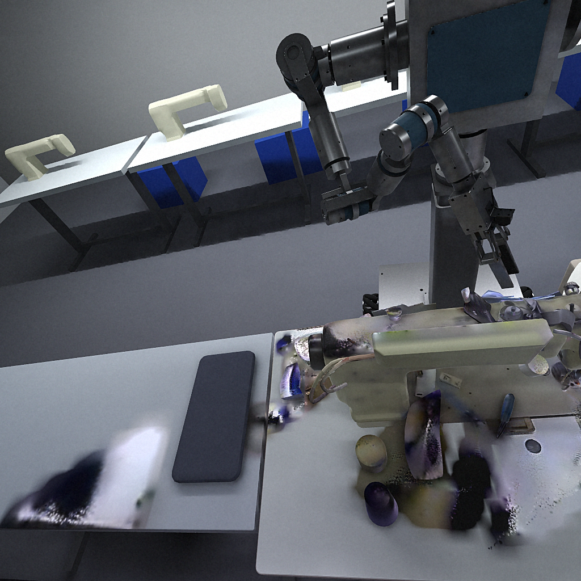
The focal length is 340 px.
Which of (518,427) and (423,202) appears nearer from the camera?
(518,427)

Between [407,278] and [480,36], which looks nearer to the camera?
[480,36]

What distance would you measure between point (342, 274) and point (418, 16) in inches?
60.64

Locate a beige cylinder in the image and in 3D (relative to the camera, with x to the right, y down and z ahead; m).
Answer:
(372, 446), at (0.163, 0.309, 0.670)

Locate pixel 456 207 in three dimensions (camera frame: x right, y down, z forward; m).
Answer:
(0.304, -0.152, 0.619)

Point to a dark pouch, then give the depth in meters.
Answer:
[419,428], 0.698 meters

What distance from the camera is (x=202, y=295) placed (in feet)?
7.726

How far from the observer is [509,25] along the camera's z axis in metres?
0.628

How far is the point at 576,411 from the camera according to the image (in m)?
0.660

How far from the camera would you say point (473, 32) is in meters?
0.644

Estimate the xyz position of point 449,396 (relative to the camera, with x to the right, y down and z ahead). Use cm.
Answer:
(35.0, 23.2, 74.3)

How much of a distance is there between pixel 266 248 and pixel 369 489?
2036mm

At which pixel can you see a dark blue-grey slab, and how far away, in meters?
[223, 422], 0.822 meters

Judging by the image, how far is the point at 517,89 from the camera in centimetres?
70.2

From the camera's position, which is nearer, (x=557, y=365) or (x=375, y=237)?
(x=557, y=365)

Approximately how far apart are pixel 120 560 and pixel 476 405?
5.092 feet

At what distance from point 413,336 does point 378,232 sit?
1.895 meters

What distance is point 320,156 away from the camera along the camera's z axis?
86.8 centimetres

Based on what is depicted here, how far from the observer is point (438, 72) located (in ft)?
2.303

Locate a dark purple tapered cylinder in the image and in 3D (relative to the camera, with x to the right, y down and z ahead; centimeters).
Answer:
(375, 500), at (14.8, 36.7, 59.1)

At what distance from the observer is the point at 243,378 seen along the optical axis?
0.890 metres
